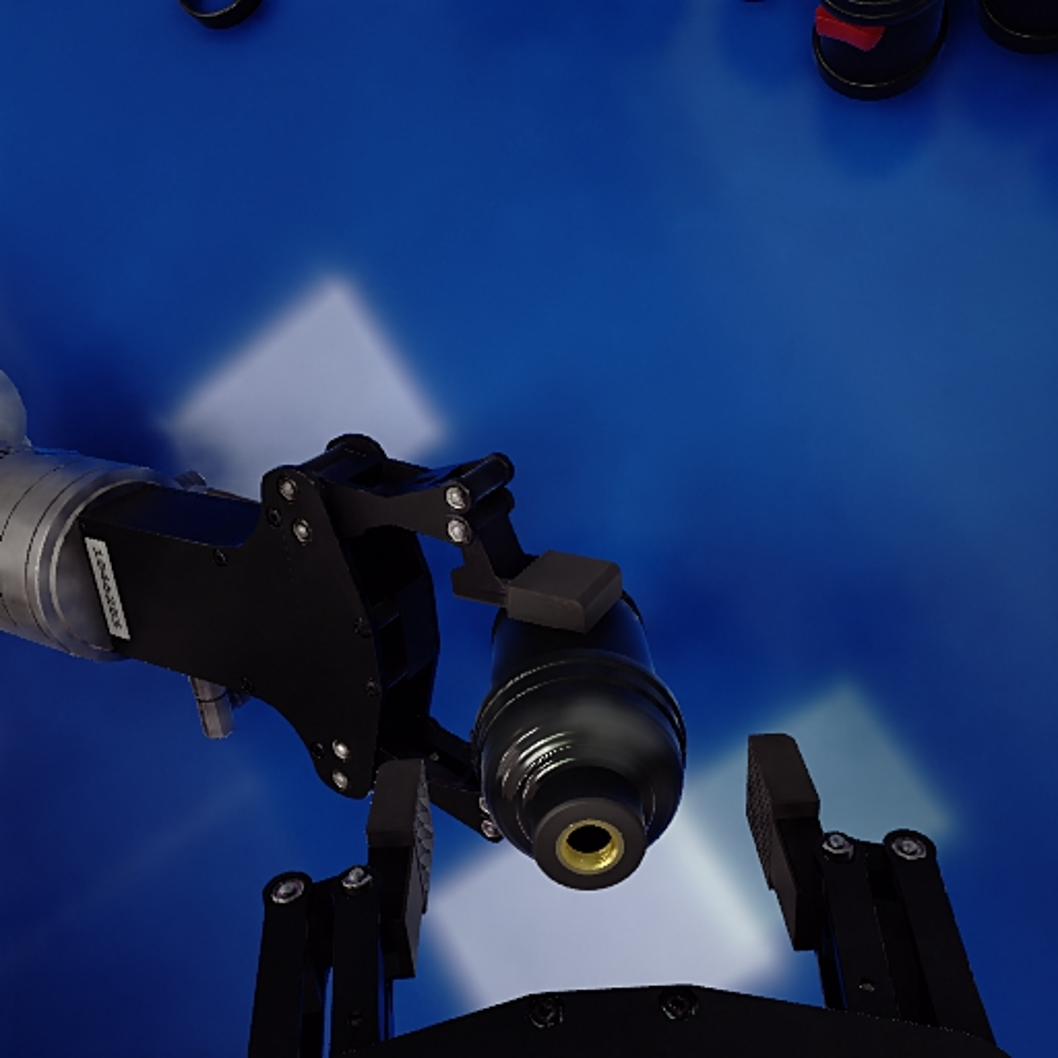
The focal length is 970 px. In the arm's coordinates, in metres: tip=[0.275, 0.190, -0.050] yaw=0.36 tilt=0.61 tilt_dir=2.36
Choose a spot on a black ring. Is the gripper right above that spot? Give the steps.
Black ring: pixel (234, 9)
Spot straight below the gripper: (620, 778)
Offset right in the picture ~ -0.155 m
Offset up in the picture ~ 0.278 m
Picture right, in the arm's axes = (cos(yaw), sin(yaw)) = (cos(0.36), sin(0.36)) = (0.936, 0.352)
Picture up, in the arm's axes = (-sin(yaw), cos(yaw)) = (-0.352, 0.936)
Move = offset right * picture right + offset up * picture up = -0.155 * (0.936, 0.352) + 0.278 * (-0.352, 0.936) = (-0.243, 0.206) m
Goal = tip + move = (0.275, 0.190) + (-0.243, 0.206) = (0.032, 0.396) m
Length of the move = sqrt((-0.243)**2 + 0.206**2) = 0.319 m
Lined up (within 0.02 m)? 0.319 >= 0.02, so no
